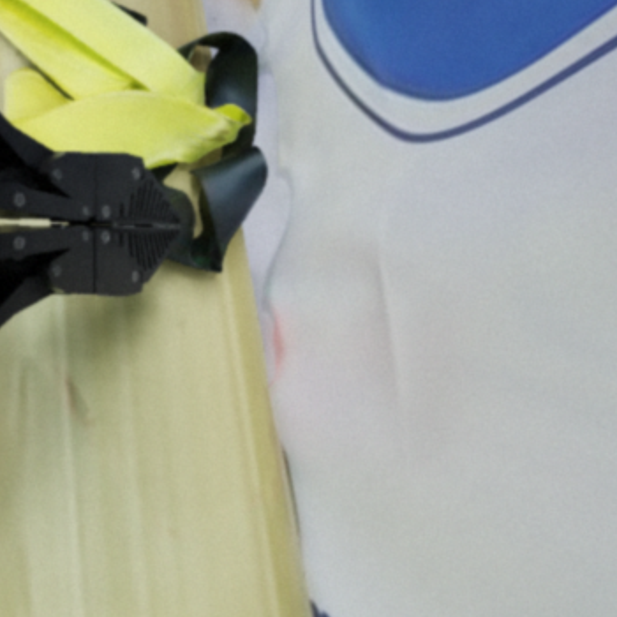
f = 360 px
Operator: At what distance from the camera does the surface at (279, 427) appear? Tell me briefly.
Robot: The surface at (279, 427) appears at a camera distance of 27.8 cm.
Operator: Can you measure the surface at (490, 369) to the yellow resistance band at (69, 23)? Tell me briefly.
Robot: The surface at (490, 369) and the yellow resistance band at (69, 23) are 30.5 cm apart.
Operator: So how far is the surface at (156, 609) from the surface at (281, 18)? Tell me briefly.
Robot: distance from the surface at (156, 609) to the surface at (281, 18) is roughly 40.5 cm
